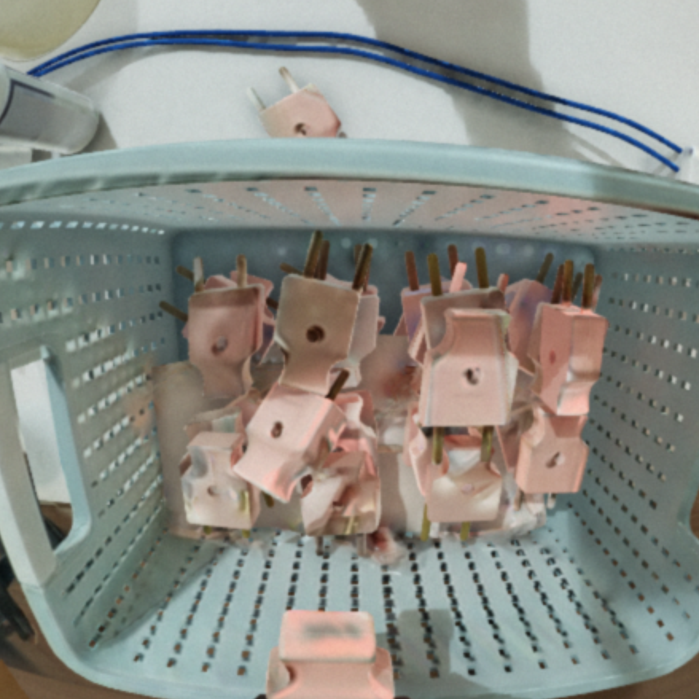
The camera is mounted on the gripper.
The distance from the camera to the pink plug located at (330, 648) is 8.7 cm.
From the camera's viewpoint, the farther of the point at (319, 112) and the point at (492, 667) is the point at (319, 112).
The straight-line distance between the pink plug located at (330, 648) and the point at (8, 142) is 23.3 cm.
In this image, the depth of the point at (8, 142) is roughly 16.1 cm.
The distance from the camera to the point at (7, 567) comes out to 26.0 cm.
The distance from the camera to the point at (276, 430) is 18.2 cm.
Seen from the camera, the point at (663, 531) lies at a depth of 16.4 cm.
